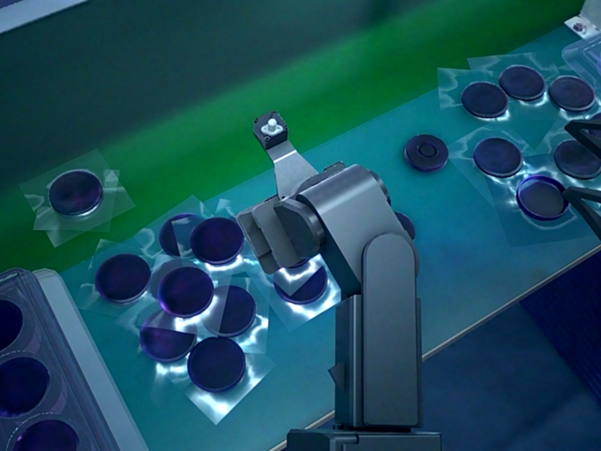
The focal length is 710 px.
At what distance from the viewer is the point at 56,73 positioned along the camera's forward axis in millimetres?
976

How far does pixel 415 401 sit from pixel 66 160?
0.569m

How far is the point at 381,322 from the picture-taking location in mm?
550

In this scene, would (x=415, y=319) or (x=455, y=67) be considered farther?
(x=455, y=67)

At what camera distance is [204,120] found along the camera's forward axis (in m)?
0.943

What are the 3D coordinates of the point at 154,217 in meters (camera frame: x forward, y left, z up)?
(0.861, 0.177, 0.009)

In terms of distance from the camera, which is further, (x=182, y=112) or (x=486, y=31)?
(x=486, y=31)

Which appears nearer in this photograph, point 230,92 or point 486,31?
point 230,92

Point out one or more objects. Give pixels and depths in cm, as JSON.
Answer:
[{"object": "thick black disc", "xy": [421, 154], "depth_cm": 91.3}, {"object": "dark purple disc", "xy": [169, 297], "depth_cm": 78.1}, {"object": "film wrapped black lid", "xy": [550, 209], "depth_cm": 88.6}]

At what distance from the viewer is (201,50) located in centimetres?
100.8

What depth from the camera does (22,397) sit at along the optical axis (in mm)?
691

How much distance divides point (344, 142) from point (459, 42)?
25.5 cm

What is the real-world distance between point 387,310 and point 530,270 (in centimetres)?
35.4

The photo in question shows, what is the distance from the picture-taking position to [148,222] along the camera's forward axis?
2.814 ft

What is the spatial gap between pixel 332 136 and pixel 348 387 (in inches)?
17.85

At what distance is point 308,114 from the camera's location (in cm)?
95.5

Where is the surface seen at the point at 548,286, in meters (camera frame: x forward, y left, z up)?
(1.508, -0.521, -0.127)

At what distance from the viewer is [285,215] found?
0.629 m
